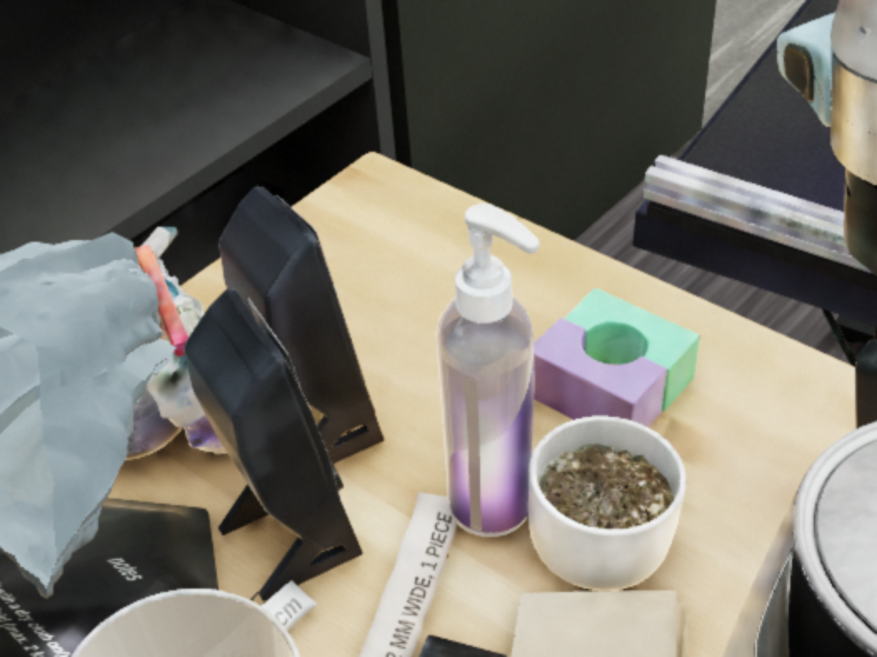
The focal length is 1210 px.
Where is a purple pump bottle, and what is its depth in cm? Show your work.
Location: (492, 464)
Opposite edges: (442, 416), (533, 416)
Apparent size = 533 - 442 = 91 px
Real size ≈ 4.6 cm
Depth = focal length × real size / apparent size = 1210 × 4.6 / 91 = 61.2 cm
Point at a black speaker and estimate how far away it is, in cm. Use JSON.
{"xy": [229, 367], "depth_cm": 55.9}
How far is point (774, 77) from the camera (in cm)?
104.3
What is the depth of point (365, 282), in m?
0.836
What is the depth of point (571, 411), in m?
0.731
